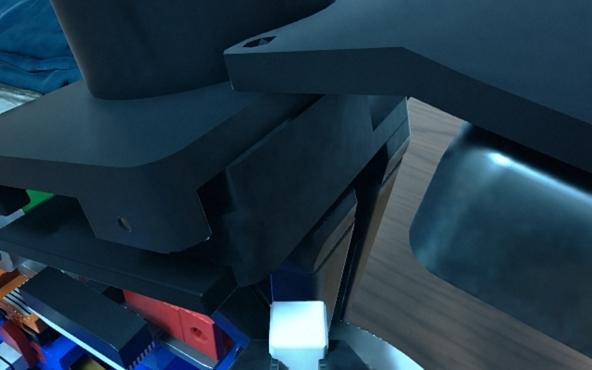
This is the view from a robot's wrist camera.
the black toothed block located at x=89, y=310 z distance from camera: 0.185 meters
depth of point x=530, y=262: 0.060 meters
the white-headed pin located at x=291, y=346 vs point x=12, y=97 nearer: The white-headed pin located at x=291, y=346
point x=39, y=77/point x=220, y=164 farther from lens: Point x=39, y=77
